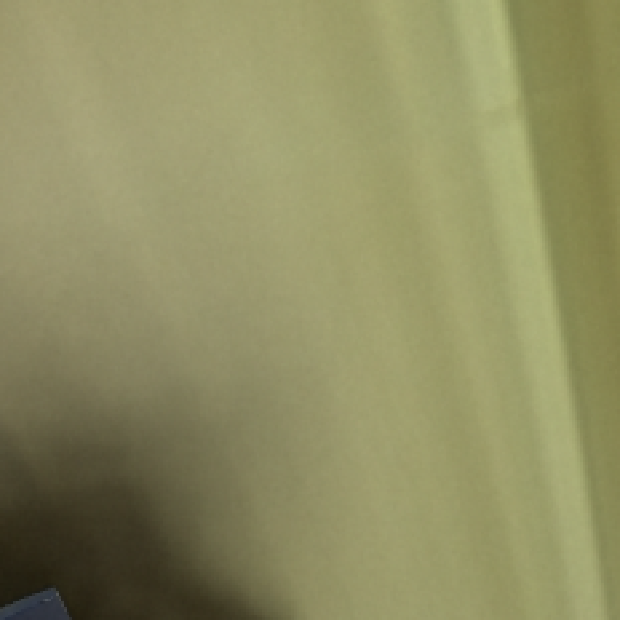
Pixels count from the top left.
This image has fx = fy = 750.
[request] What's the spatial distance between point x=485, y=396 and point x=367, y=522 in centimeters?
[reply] 2.8 centimetres
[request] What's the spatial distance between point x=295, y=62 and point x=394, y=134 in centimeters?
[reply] 1.7 centimetres
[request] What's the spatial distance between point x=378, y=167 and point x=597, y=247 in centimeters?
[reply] 4.4 centimetres
